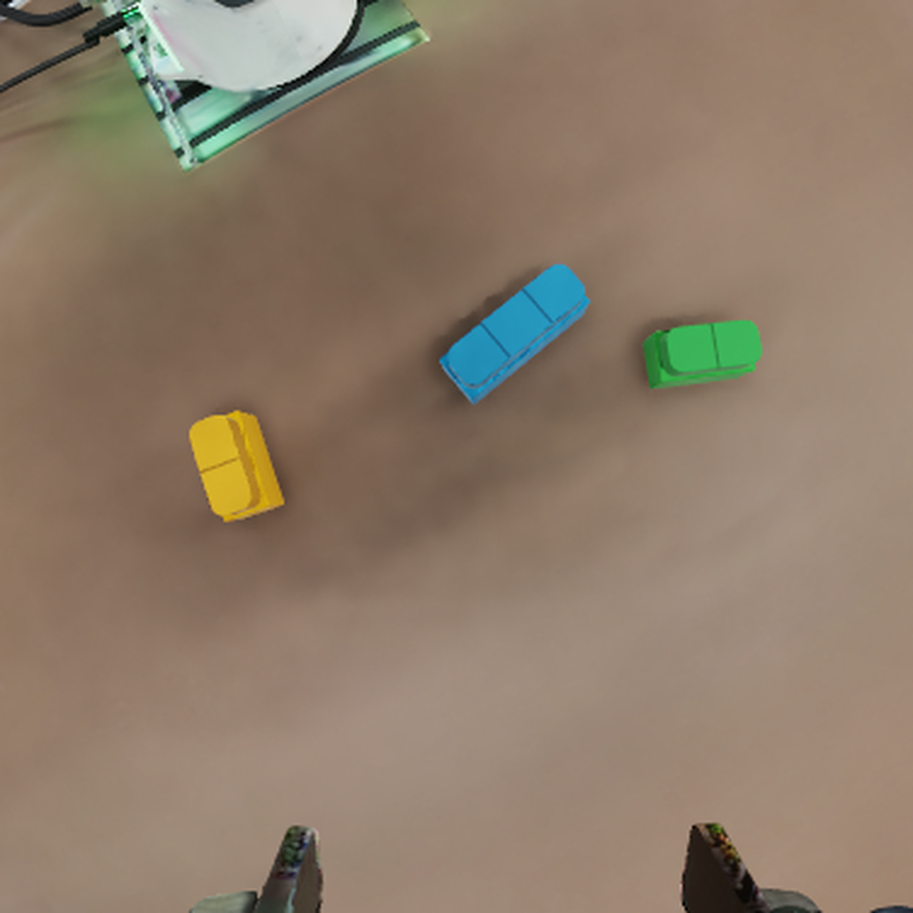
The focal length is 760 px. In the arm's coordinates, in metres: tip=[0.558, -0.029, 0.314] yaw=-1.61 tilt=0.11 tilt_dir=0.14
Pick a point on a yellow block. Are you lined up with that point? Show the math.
Yellow block: at (244, 464)
Spot straight below the gripper: (492, 616)
Error right in the picture ≈ -0.147 m
Error up in the picture ≈ 0.096 m
Picture right, in the arm's axes = (cos(yaw), sin(yaw)) = (cos(-1.61), sin(-1.61)) = (-0.039, -0.999)
Picture up, in the arm's axes = (-sin(yaw), cos(yaw)) = (0.999, -0.039)
Move = error right × picture right + error up × picture up = -0.147 × (-0.039, -0.999) + 0.096 × (0.999, -0.039) = (0.102, 0.143) m
Goal = tip + move = (0.558, -0.029) + (0.102, 0.143) = (0.660, 0.114) m
Distance to move = √(0.102² + 0.143²) = 0.176 m
Lined up (within 0.02 m)? 0.176 ≥ 0.02, so no
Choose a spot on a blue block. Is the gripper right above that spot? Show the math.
Blue block: at (508, 353)
Spot straight below the gripper: (492, 616)
Error right in the picture ≈ 0.010 m
Error up in the picture ≈ 0.161 m
Picture right, in the arm's axes = (cos(yaw), sin(yaw)) = (cos(-1.61), sin(-1.61)) = (-0.039, -0.999)
Picture up, in the arm's axes = (-sin(yaw), cos(yaw)) = (0.999, -0.039)
Move = error right × picture right + error up × picture up = 0.010 × (-0.039, -0.999) + 0.161 × (0.999, -0.039) = (0.160, -0.016) m
Goal = tip + move = (0.558, -0.029) + (0.160, -0.016) = (0.718, -0.045) m
Distance to move = √(0.160² + (-0.016)²) = 0.161 m
Lined up (within 0.02 m)? 0.161 ≥ 0.02, so no
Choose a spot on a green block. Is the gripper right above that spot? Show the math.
Green block: at (710, 348)
Spot straight below the gripper: (492, 616)
Error right in the picture ≈ 0.129 m
Error up in the picture ≈ 0.164 m
Picture right, in the arm's axes = (cos(yaw), sin(yaw)) = (cos(-1.61), sin(-1.61)) = (-0.039, -0.999)
Picture up, in the arm's axes = (-sin(yaw), cos(yaw)) = (0.999, -0.039)
Move = error right × picture right + error up × picture up = 0.129 × (-0.039, -0.999) + 0.164 × (0.999, -0.039) = (0.159, -0.135) m
Goal = tip + move = (0.558, -0.029) + (0.159, -0.135) = (0.717, -0.164) m
Distance to move = √(0.159² + (-0.135)²) = 0.209 m
Lined up (within 0.02 m)? 0.209 ≥ 0.02, so no
